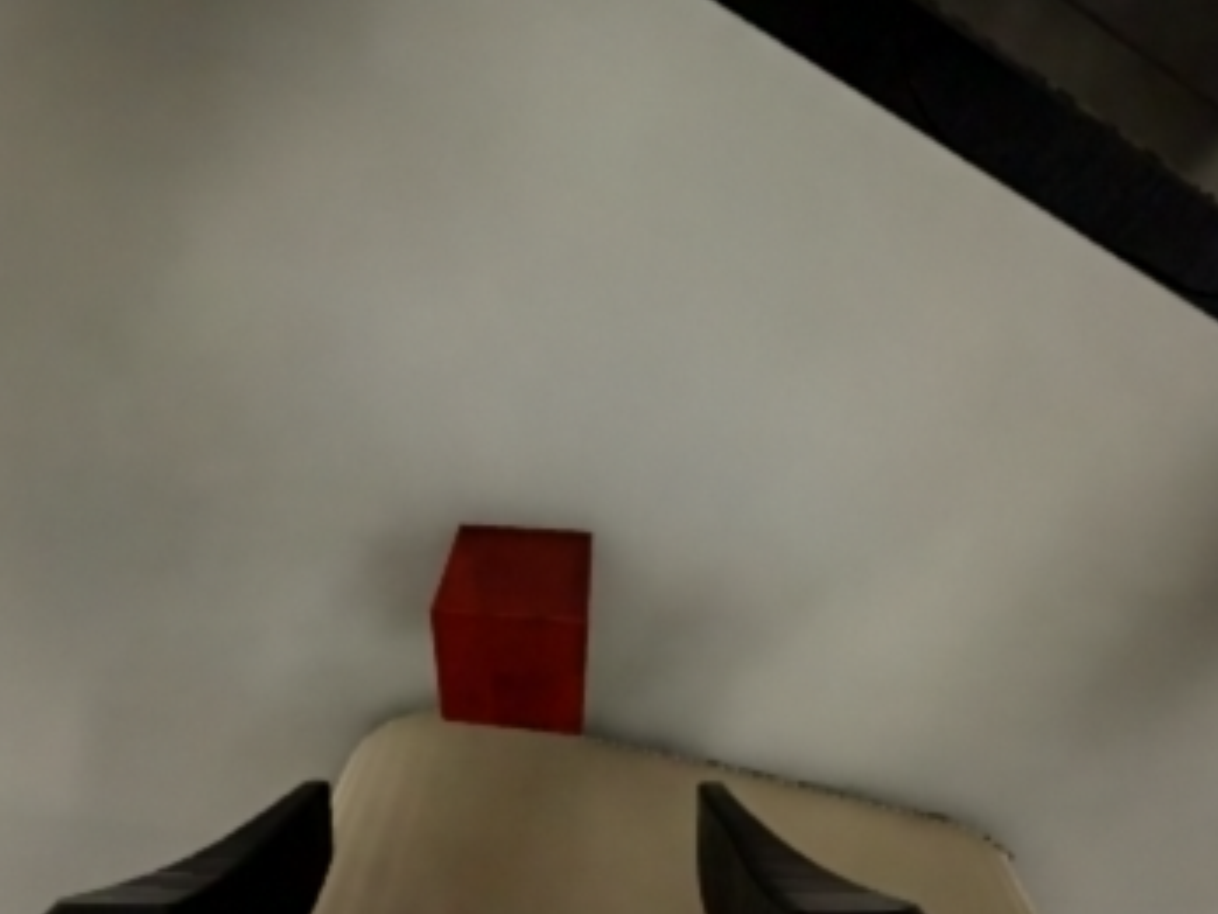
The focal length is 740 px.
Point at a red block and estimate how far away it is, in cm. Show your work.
Pixel: (505, 674)
Edges: (504, 727), (515, 525)
Size in pixels = sqrt((515 - 504)^2 + (727 - 525)^2) = 202 px
True size ≈ 6.9 cm
Distance = focal length * true size / size in pixels = 740 * 6.9 / 202 = 25.3 cm
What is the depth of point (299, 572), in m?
0.289
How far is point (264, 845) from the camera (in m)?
0.146
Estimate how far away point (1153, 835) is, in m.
0.327
